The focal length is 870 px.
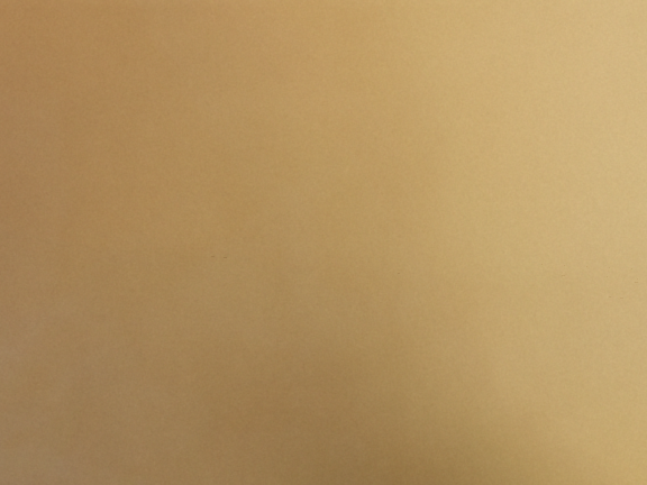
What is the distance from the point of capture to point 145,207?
267 mm

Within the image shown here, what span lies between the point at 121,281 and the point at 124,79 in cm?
6.2

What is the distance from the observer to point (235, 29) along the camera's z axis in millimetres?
265

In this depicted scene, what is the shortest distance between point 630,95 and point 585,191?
32mm

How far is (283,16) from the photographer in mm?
265

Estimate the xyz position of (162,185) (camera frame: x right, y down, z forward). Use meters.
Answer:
(-0.049, -0.017, 0.267)

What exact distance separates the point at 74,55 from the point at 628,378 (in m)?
0.194

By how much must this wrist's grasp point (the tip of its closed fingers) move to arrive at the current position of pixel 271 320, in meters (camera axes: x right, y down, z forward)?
(-0.020, 0.021, 0.137)

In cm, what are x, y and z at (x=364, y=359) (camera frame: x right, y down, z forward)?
(1.2, 3.6, 26.5)

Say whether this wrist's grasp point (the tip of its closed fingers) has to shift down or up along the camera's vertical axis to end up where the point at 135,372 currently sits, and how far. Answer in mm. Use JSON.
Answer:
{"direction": "down", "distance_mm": 37}

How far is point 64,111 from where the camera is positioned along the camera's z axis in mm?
268

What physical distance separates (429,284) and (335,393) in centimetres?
4.4

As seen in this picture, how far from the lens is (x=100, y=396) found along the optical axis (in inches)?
10.55

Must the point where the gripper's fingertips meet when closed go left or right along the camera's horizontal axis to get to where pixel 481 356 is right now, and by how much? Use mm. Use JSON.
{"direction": "right", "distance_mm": 44}

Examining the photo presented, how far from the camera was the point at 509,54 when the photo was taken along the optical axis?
0.262 meters

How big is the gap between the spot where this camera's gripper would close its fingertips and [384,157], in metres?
0.139

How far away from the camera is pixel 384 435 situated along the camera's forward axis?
26.5cm

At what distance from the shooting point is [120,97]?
0.876 feet

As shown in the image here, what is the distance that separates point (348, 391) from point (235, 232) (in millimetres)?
59

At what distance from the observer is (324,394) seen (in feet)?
0.871

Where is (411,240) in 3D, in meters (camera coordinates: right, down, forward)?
(0.027, -0.001, 0.264)
